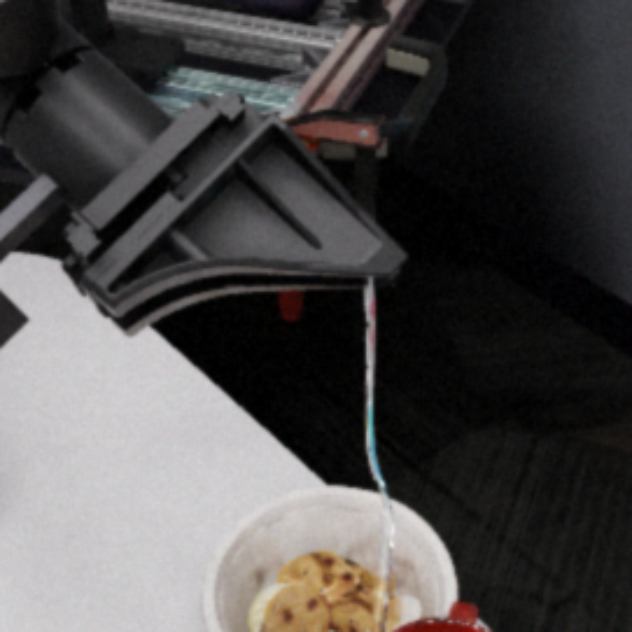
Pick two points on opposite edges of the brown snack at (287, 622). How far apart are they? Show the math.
Actual size ~ 4.4 cm
Edge pixels: (261, 622), (330, 622)
Size in pixels = 330 - 261 = 69 px
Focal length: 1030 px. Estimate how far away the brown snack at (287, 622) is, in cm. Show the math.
Depth = focal length * actual size / size in pixels = 1030 * 4.4 / 69 = 65.7 cm
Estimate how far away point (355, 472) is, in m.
1.76
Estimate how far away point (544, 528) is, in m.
1.67
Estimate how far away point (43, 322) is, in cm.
91.2
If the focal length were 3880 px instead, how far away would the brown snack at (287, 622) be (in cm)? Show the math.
Depth = focal length * actual size / size in pixels = 3880 * 4.4 / 69 = 247.4 cm
